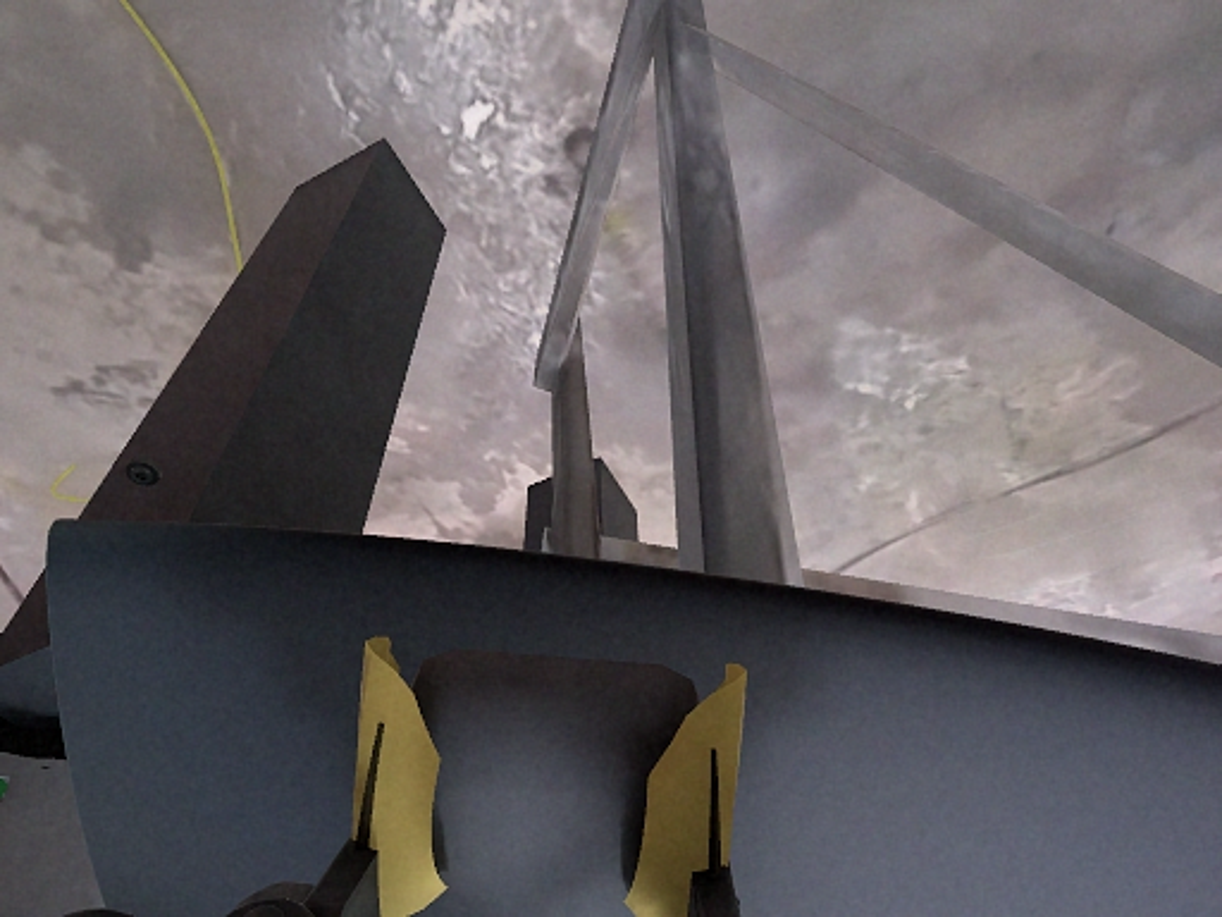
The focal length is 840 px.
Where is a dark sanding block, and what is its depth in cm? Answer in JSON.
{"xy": [588, 772], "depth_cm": 13.5}
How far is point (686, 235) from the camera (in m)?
0.448
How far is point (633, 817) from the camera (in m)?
0.134
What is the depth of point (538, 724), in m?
0.138
